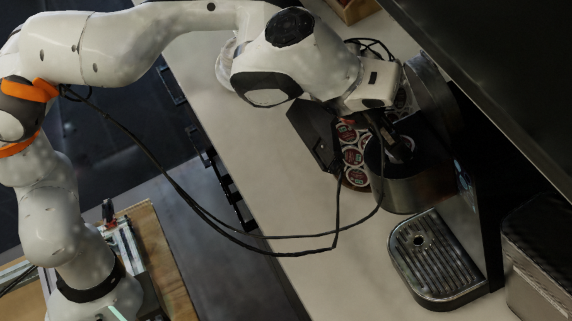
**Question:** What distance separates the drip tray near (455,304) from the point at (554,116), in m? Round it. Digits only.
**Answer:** 0.7

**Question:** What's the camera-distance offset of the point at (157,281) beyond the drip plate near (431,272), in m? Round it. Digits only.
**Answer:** 0.4

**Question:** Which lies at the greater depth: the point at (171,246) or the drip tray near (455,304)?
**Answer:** point at (171,246)

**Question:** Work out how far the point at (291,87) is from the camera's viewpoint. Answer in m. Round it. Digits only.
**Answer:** 1.2

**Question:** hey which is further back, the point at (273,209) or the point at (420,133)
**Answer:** point at (273,209)

